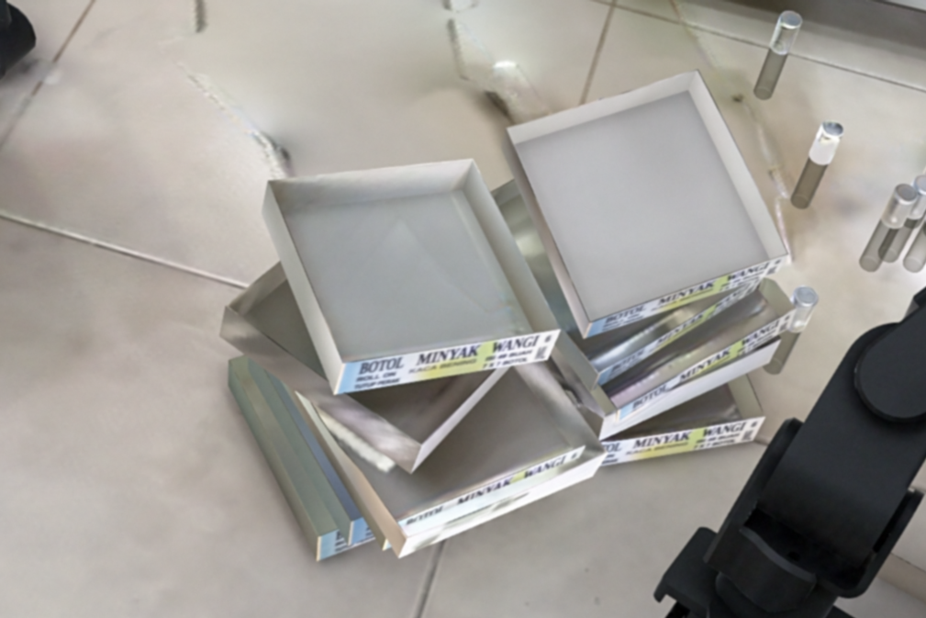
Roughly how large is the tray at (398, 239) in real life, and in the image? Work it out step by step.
Real span ≈ 14.9 cm
Edge pixels: (291, 289), (520, 251)
Apparent span = √((520 - 291)² + (289 - 251)²) = 232 px
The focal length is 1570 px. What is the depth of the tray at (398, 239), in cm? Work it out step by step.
Depth = focal length × real span / apparent span = 1570 × 14.9 / 232 = 100.8 cm
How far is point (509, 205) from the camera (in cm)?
108.4
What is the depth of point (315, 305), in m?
0.921
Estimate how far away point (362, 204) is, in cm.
101.7
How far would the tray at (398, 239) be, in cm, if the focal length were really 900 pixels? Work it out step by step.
Depth = focal length × real span / apparent span = 900 × 14.9 / 232 = 57.8 cm
